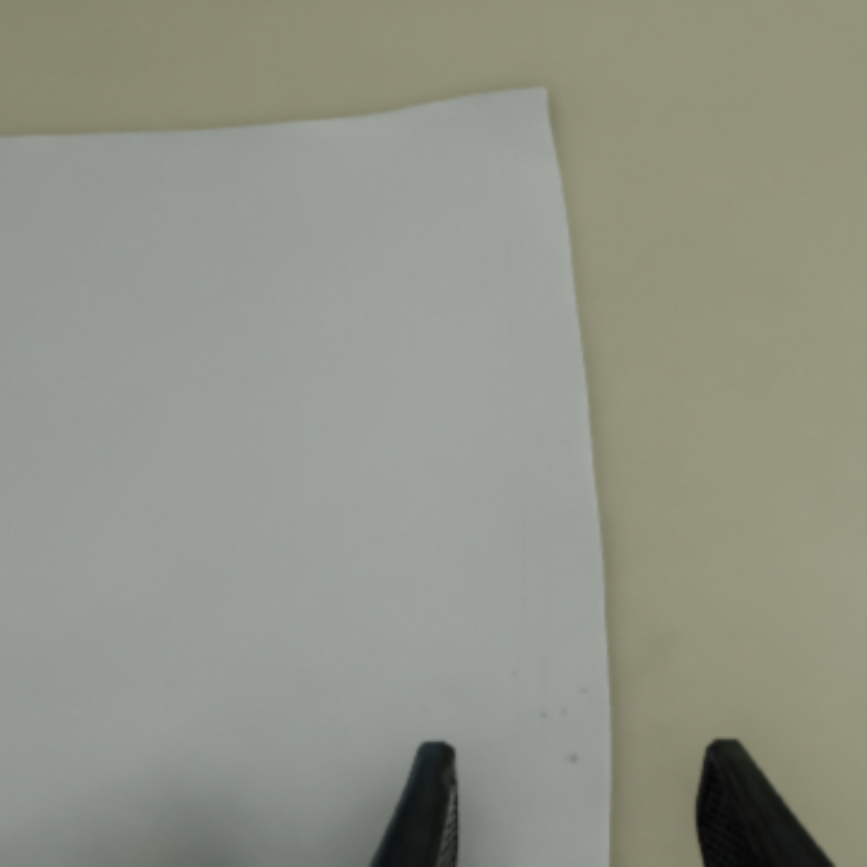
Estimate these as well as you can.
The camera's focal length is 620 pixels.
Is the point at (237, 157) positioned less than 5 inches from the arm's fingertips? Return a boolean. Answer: false
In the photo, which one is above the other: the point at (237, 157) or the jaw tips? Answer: the point at (237, 157)
